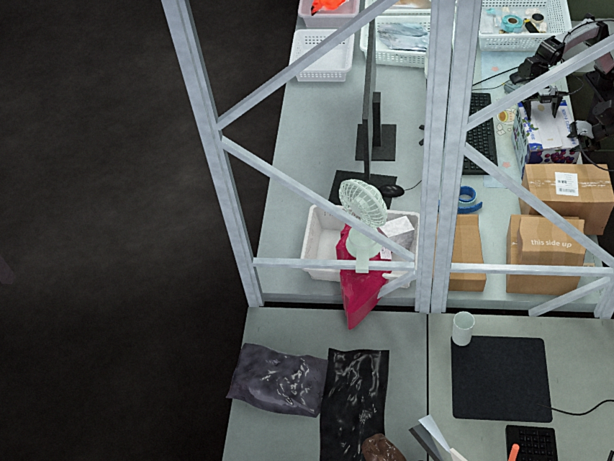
Of the teal tape roll at (507, 21) and the spot at pixel (470, 240), which has the smaller depth?
The spot at pixel (470, 240).
Of the spot at pixel (525, 108) and the spot at pixel (408, 6), which has the smaller depth?
The spot at pixel (525, 108).
Of the spot at pixel (556, 345) and the spot at pixel (209, 398), which has the smaller depth?
The spot at pixel (556, 345).
Could you estimate how far the spot at pixel (598, 132) is from the camera?
2.50 metres.
How far apart, point to point, are the spot at pixel (556, 345) and the teal tape roll at (507, 21)?
1.61 metres.
Camera distance of the spot at pixel (367, 176)?
2.69 metres.
what's the real distance the spot at pixel (470, 240) to the spot at pixel (408, 6)
1.32 metres.
